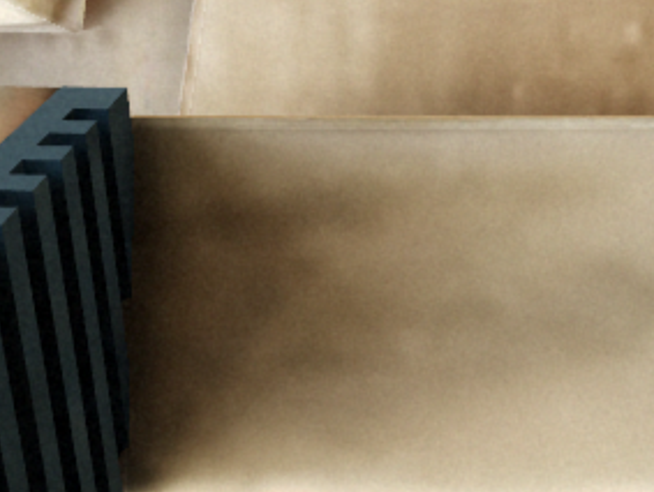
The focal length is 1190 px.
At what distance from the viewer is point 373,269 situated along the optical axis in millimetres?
74

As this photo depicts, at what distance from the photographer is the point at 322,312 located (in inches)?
2.94

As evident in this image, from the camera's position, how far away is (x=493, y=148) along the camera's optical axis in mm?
73

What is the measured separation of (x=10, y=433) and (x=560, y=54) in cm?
5.4

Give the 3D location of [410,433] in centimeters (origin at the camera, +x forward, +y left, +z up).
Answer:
(7.4, -0.5, -1.2)

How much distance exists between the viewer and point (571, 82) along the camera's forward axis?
9.3 cm

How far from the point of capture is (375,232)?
0.243 ft

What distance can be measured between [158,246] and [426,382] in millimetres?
19

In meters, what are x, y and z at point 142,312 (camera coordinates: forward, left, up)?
(0.076, 0.011, -0.004)

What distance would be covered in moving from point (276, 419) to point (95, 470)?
11 millimetres

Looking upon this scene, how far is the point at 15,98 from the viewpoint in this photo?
0.074m

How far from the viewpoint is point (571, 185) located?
0.072 meters

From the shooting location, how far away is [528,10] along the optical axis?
0.094 m
